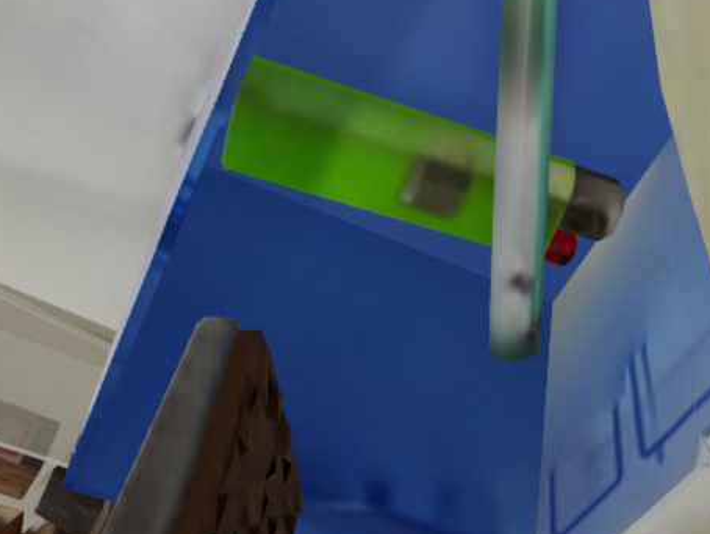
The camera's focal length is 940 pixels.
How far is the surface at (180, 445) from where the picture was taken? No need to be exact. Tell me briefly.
That's 8 centimeters.
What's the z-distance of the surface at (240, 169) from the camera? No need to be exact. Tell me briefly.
Its depth is about 20 centimeters.
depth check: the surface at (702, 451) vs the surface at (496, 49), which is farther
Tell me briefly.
The surface at (496, 49) is more distant.
